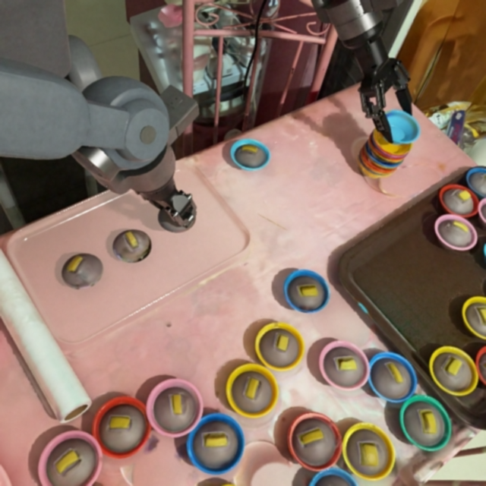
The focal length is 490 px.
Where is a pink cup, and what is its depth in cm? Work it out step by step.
Position in the image: (179, 382)
Endpoints: (174, 379), (174, 437)
Size in the image = 437 - 379 = 58 px
Physical size ≈ 7.7 cm
Depth = focal length * physical size / size in the image = 490 * 7.7 / 58 = 65.1 cm
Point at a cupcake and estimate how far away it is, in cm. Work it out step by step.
Position in the image: (310, 290)
Endpoints: (284, 291), (329, 291)
Size in the image = 329 - 284 = 45 px
Physical size ≈ 7.6 cm
Depth = focal length * physical size / size in the image = 490 * 7.6 / 45 = 82.8 cm
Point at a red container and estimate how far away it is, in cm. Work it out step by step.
Position in the image: (318, 449)
Endpoints: (296, 460), (334, 422)
Size in the image = sqrt((334 - 296)^2 + (460 - 422)^2) = 54 px
Physical size ≈ 7.6 cm
Depth = focal length * physical size / size in the image = 490 * 7.6 / 54 = 69.0 cm
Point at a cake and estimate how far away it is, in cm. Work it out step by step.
Position in the image: (81, 460)
Endpoints: (47, 462), (96, 462)
Size in the image = 96 - 47 = 49 px
Physical size ≈ 6.1 cm
Depth = focal length * physical size / size in the image = 490 * 6.1 / 49 = 61.0 cm
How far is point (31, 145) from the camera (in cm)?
40.4
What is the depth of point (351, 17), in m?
0.751
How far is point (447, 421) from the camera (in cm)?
71.3
